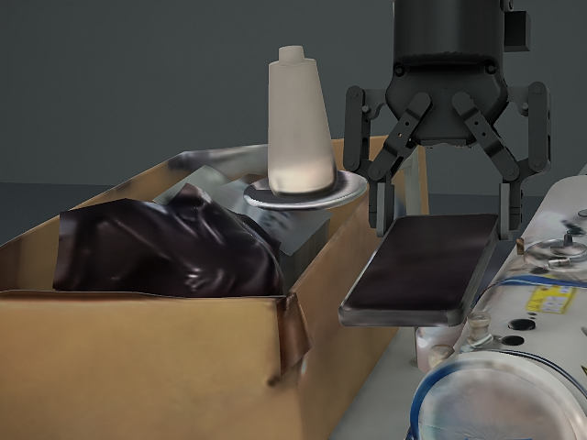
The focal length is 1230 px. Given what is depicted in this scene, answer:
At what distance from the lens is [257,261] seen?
3.736ft

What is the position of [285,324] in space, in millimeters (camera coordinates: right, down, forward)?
(-7, 92, 1092)

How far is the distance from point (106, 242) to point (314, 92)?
0.261 meters

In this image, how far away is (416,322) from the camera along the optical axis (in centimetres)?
71.5

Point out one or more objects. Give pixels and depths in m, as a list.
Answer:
- black smartphone (399, 282): 0.757 m
- thread cone (304, 170): 1.146 m

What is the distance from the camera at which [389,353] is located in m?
1.389

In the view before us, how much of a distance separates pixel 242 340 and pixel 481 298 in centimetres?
27.1

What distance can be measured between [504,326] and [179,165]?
872 millimetres

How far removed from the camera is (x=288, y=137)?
3.744 feet

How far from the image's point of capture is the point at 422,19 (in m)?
0.812

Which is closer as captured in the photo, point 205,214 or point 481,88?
point 481,88

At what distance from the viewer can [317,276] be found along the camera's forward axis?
1.165 metres

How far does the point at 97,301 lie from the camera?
1.129 m

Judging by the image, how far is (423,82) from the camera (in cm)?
83.6

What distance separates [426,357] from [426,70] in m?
0.218

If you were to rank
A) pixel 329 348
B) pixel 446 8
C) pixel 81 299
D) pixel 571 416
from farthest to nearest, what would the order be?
pixel 329 348
pixel 81 299
pixel 446 8
pixel 571 416

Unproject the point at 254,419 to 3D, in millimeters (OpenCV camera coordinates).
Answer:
(-36, 184, 1136)

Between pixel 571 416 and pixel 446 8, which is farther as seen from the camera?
pixel 446 8
